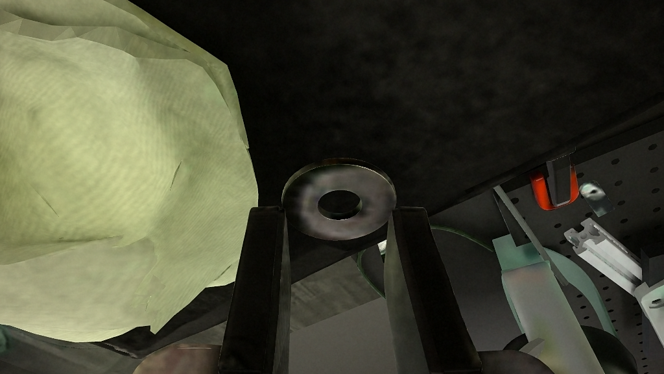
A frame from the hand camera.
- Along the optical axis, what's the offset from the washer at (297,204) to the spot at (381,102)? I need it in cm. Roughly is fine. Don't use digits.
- Eleven centimetres
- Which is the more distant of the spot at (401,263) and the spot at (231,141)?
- The spot at (231,141)
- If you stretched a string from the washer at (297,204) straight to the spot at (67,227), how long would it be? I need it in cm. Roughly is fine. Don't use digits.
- Eleven centimetres
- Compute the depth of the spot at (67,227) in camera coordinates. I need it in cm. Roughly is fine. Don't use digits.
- Fourteen centimetres
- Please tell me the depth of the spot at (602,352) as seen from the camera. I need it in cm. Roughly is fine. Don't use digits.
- Twenty-five centimetres
